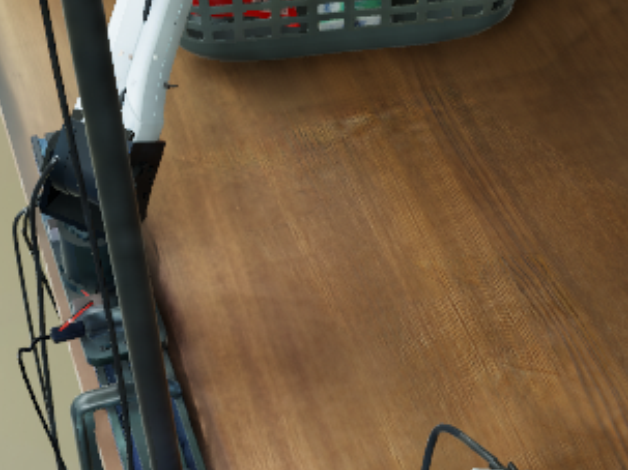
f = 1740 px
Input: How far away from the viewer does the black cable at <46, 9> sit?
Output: 1.01 metres
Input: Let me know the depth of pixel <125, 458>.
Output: 1.38 metres
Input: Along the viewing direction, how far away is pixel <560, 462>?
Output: 1.40 metres
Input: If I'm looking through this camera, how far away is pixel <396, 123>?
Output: 1.68 metres
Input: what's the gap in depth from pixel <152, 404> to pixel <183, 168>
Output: 0.40 metres
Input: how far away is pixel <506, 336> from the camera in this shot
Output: 1.49 metres
